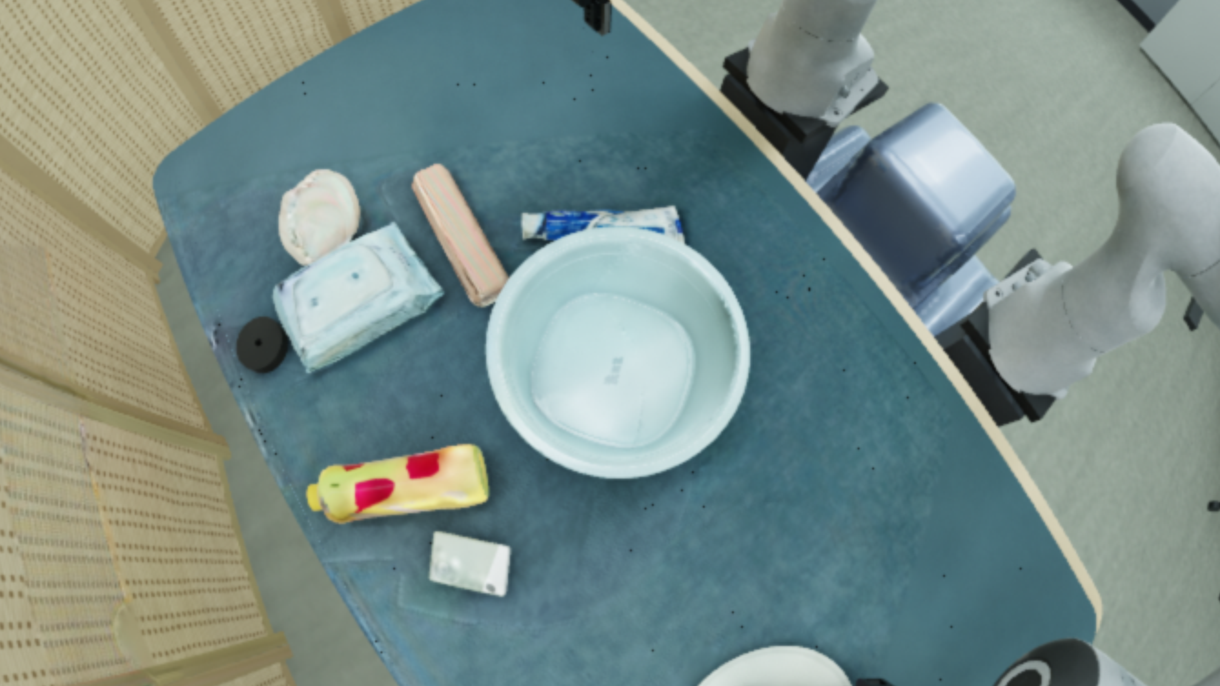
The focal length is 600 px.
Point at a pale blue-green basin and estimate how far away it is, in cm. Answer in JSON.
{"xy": [618, 326], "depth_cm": 66.6}
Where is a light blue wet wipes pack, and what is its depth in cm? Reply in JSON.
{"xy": [332, 295], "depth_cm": 59.9}
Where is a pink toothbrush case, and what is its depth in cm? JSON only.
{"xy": [427, 184], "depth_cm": 68.3}
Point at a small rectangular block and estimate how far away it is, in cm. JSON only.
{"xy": [472, 566], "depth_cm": 55.6}
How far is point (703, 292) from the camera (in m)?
0.61
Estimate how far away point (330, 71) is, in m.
0.77
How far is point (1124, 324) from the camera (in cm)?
48.1
